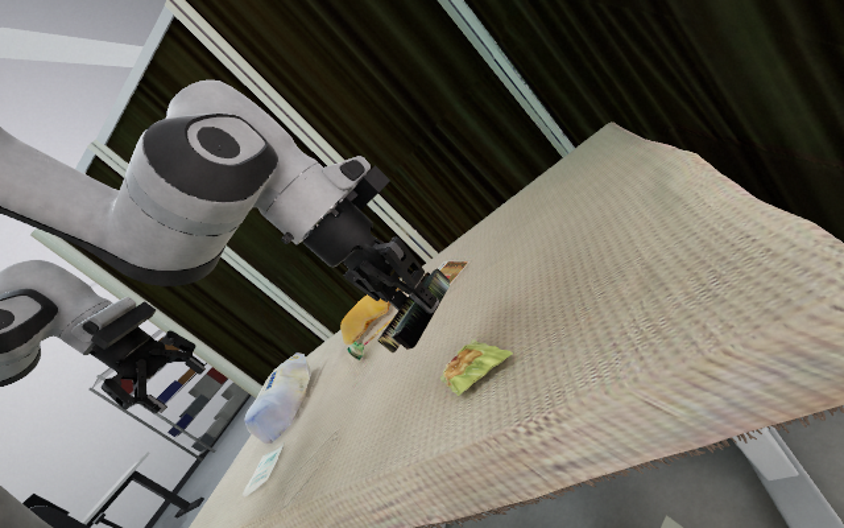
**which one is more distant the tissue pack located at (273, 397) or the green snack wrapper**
The tissue pack

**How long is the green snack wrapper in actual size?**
74 millimetres

